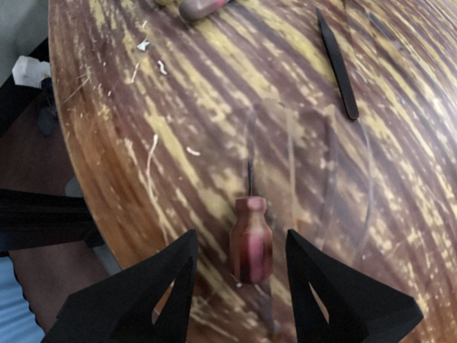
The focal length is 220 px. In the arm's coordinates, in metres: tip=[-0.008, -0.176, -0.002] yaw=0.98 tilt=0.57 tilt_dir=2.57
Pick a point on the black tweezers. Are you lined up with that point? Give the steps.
Black tweezers: at (331, 53)
Going straight down, the gripper lands at: (242, 234)
Gap right in the image ≈ 0.068 m
Gap up in the image ≈ 0.126 m
Image right, in the arm's axes = (cos(yaw), sin(yaw)) = (cos(0.98), sin(0.98)) = (0.557, 0.830)
Image up, in the arm's axes = (-sin(yaw), cos(yaw)) = (-0.830, 0.557)
Move = gap right * image right + gap up * image up = 0.068 * (0.557, 0.830) + 0.126 * (-0.830, 0.557) = (-0.067, 0.127) m
Target = tip + move = (-0.008, -0.176) + (-0.067, 0.127) = (-0.075, -0.049) m
Length of the move = sqrt((-0.067)^2 + 0.127^2) = 0.144 m
Lined up (within 0.02 m)? 0.144 >= 0.02, so no
